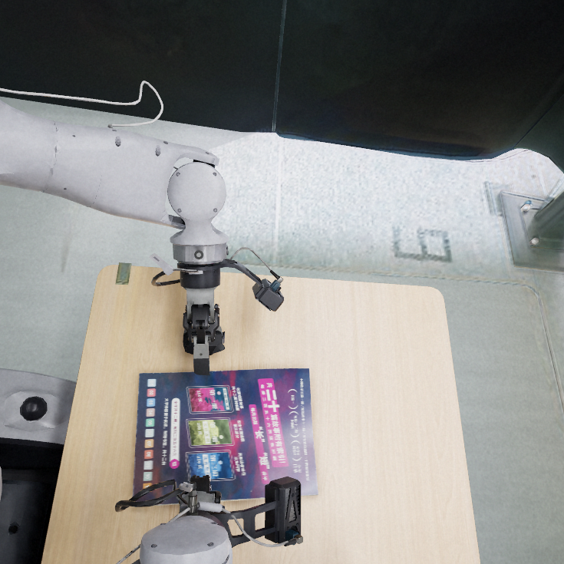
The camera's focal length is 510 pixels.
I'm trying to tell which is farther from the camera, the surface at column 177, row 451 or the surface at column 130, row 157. The surface at column 177, row 451 is deeper.
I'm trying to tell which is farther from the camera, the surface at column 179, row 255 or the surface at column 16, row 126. The surface at column 179, row 255 is deeper.
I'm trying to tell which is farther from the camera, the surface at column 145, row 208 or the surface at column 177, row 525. The surface at column 145, row 208 is deeper.
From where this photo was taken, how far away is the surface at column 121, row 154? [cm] The surface at column 121, row 154 sits about 59.0 centimetres away.
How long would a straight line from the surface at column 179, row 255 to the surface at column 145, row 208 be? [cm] approx 9.0 centimetres
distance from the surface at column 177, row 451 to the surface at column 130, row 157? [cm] My estimate is 41.3 centimetres.
